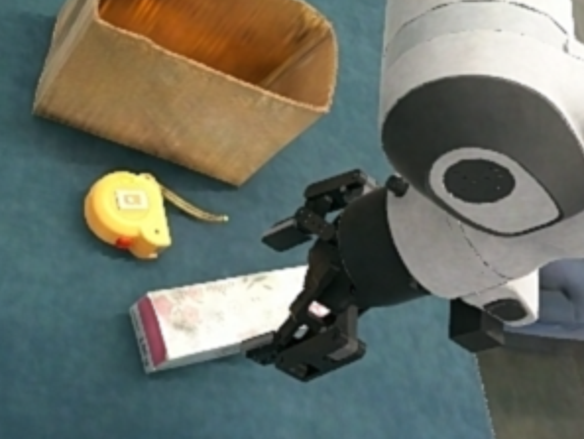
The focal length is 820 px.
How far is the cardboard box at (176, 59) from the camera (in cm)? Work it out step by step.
Actual span ≈ 25.9 cm
Edge pixels: (63, 6), (311, 123)
Span in the image = √((311 − 63)² + (123 − 6)²) = 274 px
Depth = focal length × actual span / span in the image = 820 × 25.9 / 274 = 77.5 cm
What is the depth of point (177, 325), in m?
0.692
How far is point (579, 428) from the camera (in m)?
2.105
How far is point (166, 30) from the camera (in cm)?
84.5
